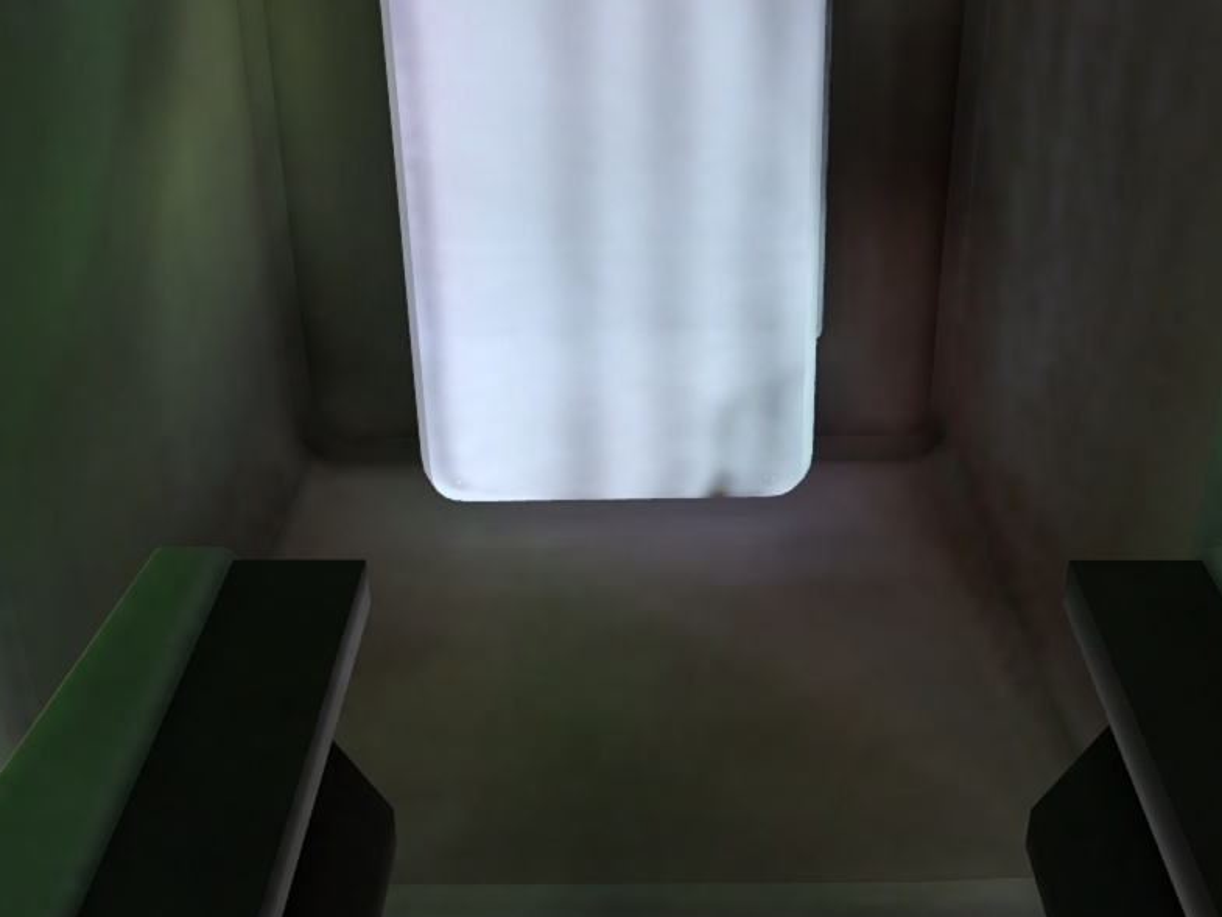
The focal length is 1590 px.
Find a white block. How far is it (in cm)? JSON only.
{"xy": [656, 284], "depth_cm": 24.8}
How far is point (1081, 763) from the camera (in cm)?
9.6
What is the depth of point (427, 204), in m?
0.241
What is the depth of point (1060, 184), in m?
0.228
